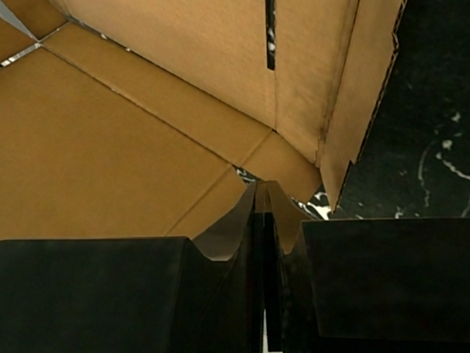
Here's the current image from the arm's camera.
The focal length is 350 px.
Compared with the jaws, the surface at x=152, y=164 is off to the left.
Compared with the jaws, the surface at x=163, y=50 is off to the left.
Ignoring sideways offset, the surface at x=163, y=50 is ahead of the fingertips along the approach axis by 99 mm.
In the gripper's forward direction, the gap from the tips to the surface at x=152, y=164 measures 29 mm.
